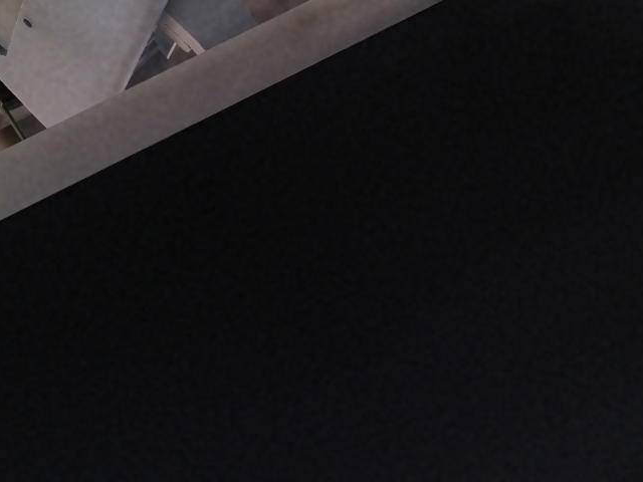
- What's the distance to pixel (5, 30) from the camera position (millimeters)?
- About 800 millimeters
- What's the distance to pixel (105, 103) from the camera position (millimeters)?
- About 639 millimeters
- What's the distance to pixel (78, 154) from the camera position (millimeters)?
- About 629 millimeters
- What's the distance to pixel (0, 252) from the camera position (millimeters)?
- About 613 millimeters
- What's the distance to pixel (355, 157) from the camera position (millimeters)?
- About 626 millimeters
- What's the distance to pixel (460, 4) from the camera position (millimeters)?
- About 654 millimeters
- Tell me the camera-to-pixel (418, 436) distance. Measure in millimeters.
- About 578 millimeters
